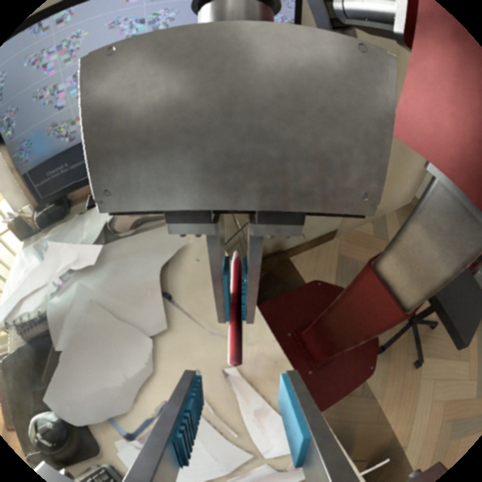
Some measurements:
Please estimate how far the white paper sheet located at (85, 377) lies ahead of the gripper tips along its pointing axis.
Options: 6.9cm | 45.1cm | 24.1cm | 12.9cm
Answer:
12.9cm
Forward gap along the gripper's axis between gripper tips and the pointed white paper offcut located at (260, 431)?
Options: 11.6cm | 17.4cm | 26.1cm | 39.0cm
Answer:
11.6cm
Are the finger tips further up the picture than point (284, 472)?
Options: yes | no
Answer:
yes
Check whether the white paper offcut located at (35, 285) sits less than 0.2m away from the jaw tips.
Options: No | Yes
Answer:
No
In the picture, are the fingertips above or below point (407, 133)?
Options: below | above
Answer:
below
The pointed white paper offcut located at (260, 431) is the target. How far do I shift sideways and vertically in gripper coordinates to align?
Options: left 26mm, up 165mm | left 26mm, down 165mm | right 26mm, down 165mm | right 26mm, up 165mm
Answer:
right 26mm, down 165mm
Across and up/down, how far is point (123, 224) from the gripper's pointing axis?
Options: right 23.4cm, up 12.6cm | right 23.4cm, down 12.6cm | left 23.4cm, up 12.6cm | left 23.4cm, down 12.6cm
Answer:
left 23.4cm, up 12.6cm
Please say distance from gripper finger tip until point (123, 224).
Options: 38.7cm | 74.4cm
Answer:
38.7cm
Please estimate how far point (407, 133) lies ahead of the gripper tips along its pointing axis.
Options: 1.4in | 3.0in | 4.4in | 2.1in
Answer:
3.0in
